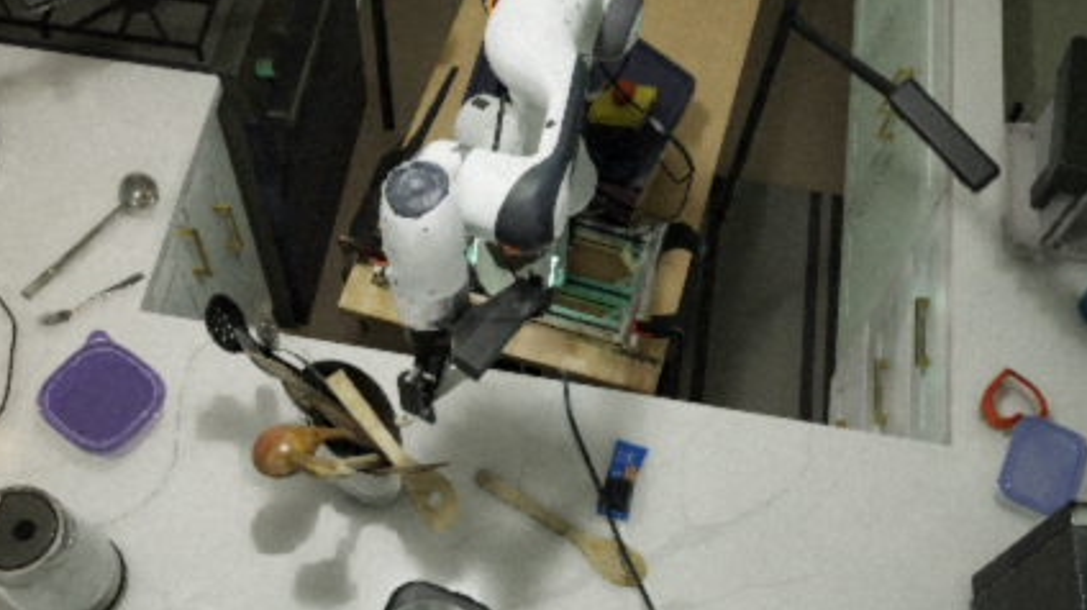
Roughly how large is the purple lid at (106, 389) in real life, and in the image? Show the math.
Real span ~ 16.2 cm
Edges: (61, 435), (138, 359)
Apparent span = sqrt((138 - 61)**2 + (435 - 359)**2) = 108 px
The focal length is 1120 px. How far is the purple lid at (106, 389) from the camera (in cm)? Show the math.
Depth = focal length * real span / apparent span = 1120 * 16.2 / 108 = 168.0 cm
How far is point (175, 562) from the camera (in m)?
1.65
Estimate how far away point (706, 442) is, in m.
1.77
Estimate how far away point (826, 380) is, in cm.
287.1
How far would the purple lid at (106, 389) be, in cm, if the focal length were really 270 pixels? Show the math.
Depth = focal length * real span / apparent span = 270 * 16.2 / 108 = 40.5 cm
